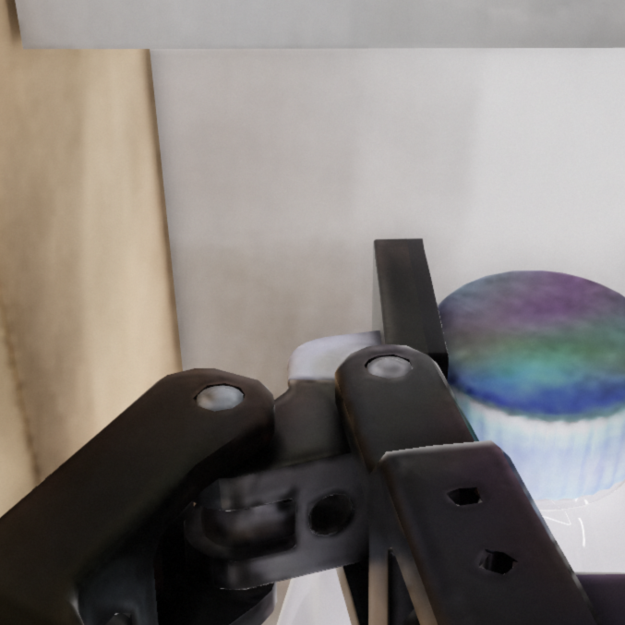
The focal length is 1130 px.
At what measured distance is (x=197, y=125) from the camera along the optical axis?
0.611 feet

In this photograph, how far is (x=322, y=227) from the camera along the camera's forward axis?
19.7cm

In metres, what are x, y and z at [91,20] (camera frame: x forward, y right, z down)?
(0.107, -0.021, -0.027)

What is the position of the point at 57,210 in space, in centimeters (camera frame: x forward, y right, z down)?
(12.6, -2.8, -1.1)

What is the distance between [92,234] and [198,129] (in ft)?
0.159

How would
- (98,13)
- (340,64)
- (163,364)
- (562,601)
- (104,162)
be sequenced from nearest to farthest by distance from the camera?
(562,601)
(98,13)
(104,162)
(340,64)
(163,364)

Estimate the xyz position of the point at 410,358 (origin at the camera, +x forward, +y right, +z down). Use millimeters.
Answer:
(126, 11, 5)

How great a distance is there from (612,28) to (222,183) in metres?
0.097

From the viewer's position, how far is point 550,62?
0.586 feet

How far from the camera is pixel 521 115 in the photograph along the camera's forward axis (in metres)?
0.184

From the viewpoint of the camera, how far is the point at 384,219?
196mm

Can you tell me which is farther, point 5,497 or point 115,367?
point 115,367

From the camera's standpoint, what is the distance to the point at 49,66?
12.2cm

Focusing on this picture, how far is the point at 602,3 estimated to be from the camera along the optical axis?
0.104 meters

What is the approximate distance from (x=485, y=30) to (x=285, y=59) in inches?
3.04

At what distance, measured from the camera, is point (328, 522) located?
12.6 centimetres

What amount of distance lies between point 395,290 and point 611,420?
0.105 ft

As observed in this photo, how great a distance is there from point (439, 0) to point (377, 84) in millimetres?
77

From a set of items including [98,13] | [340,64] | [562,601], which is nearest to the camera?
[562,601]

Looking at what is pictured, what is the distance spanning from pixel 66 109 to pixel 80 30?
0.078 feet

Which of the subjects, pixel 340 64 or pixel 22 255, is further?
pixel 340 64

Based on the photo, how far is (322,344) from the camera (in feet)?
0.462
